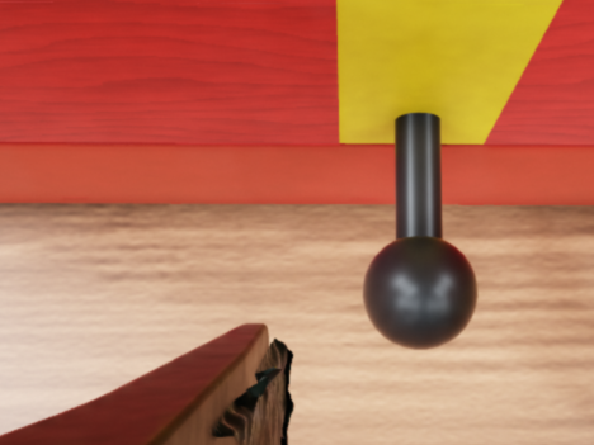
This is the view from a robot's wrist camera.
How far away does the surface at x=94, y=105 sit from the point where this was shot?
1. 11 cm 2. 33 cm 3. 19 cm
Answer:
1. 11 cm
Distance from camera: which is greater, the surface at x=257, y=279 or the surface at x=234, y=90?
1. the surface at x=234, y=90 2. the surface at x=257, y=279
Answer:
2. the surface at x=257, y=279
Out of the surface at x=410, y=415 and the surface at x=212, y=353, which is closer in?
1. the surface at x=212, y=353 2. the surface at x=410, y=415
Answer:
1. the surface at x=212, y=353
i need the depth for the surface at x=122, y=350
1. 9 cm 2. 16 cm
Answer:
2. 16 cm
